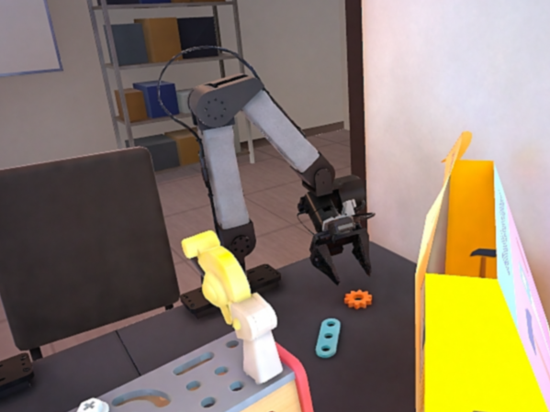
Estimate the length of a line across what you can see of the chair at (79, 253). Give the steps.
True span ≈ 45.2 cm
Edges: (59, 159), (95, 328)
Span in pixels = √((95 − 59)² + (328 − 159)²) = 173 px
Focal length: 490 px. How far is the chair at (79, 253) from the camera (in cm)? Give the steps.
Distance from the camera = focal length × true span / span in pixels = 490 × 45.2 / 173 = 128.0 cm
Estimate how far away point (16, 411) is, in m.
0.741
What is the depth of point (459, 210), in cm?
83.4
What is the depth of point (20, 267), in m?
1.204
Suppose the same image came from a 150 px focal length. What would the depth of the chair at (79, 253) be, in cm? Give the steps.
Distance from the camera = focal length × true span / span in pixels = 150 × 45.2 / 173 = 39.2 cm
